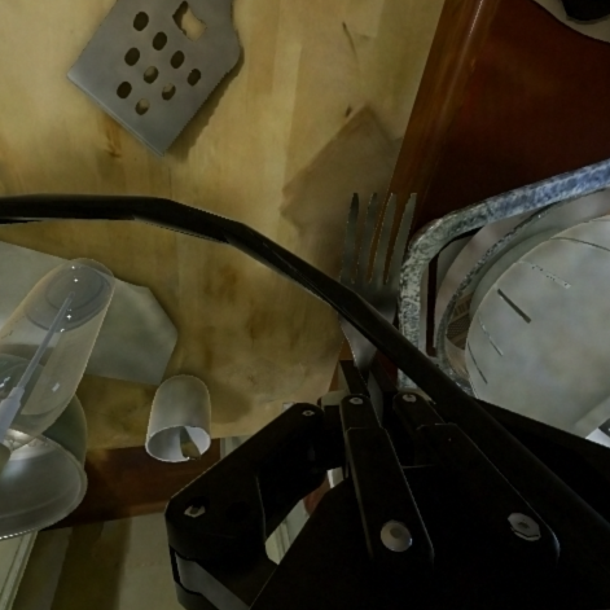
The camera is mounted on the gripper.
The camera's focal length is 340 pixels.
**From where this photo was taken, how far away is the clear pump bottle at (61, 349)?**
26.8cm

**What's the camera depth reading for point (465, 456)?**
8.7cm

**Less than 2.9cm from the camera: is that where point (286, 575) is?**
no

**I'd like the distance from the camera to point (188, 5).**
28.1cm

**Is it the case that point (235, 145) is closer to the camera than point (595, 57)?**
no

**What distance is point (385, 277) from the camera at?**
29.7cm

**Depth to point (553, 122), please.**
24.6cm

